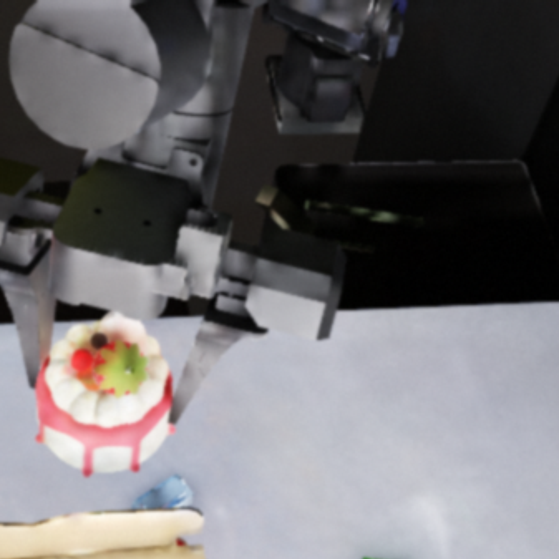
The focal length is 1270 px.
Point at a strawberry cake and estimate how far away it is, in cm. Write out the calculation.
Pixel: (82, 410)
Opposite edges: (98, 320), (107, 472)
Size in the image = sqrt((107 - 98)**2 + (472 - 320)**2) = 152 px
Actual size ~ 7.2 cm
Distance = focal length * actual size / size in the image = 1270 * 7.2 / 152 = 60.2 cm
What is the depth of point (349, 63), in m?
0.86
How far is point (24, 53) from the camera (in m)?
0.45
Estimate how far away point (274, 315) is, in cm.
55.0
